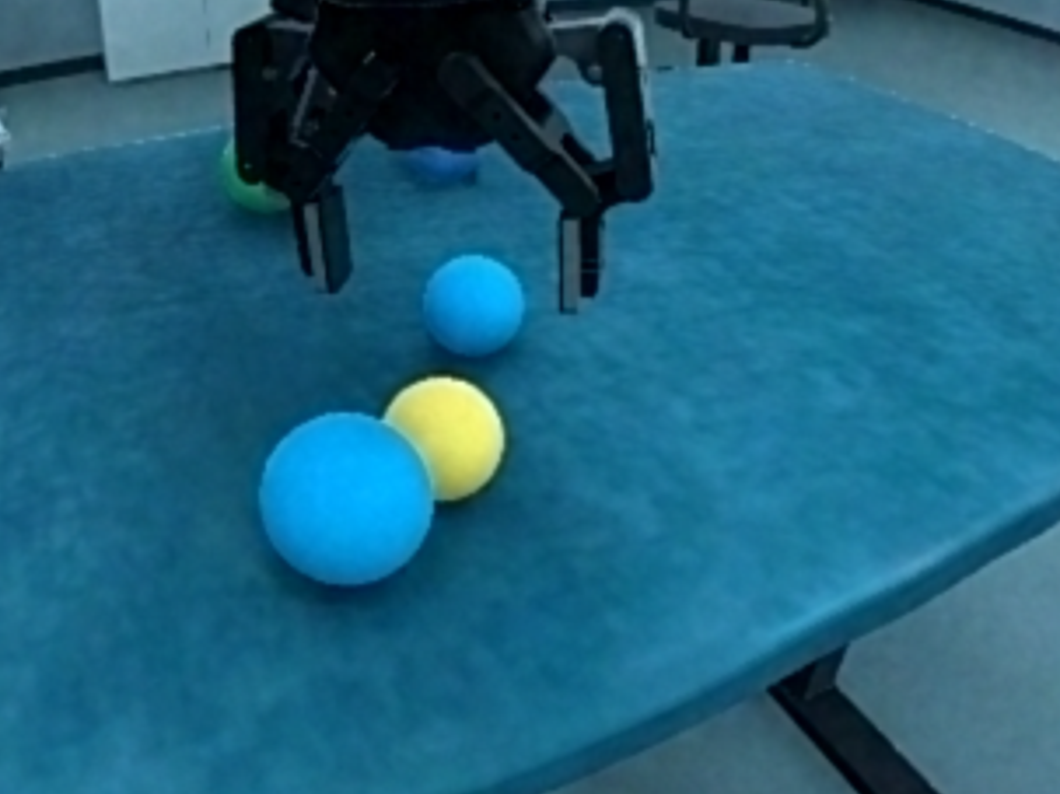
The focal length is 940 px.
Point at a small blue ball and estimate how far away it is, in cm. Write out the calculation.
Location: (481, 302)
Endpoints: (437, 340), (508, 269)
Size in pixels = √((508 − 437)² + (340 − 269)²) = 100 px
Real size ≈ 5.0 cm
Distance from the camera = focal length × real size ÷ size in pixels = 940 × 5.0 ÷ 100 = 47.0 cm
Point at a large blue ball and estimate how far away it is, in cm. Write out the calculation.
Location: (369, 494)
Endpoints: (259, 498), (433, 498)
Size in pixels = 433 − 259 = 174 px
Real size ≈ 6.1 cm
Distance from the camera = focal length × real size ÷ size in pixels = 940 × 6.1 ÷ 174 = 33.0 cm
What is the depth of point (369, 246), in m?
0.601
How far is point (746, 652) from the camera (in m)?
0.292
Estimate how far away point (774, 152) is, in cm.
74.8
